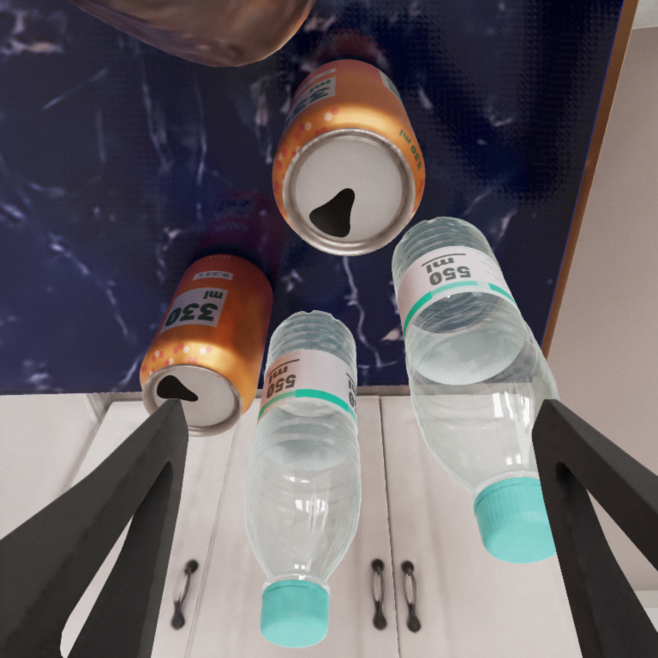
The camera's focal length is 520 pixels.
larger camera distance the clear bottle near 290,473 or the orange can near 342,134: the clear bottle
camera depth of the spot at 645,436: 1.583 m
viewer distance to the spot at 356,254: 0.228 m
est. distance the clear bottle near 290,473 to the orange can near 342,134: 0.162 m
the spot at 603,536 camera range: 0.115 m
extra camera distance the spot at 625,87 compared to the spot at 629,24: 0.725 m
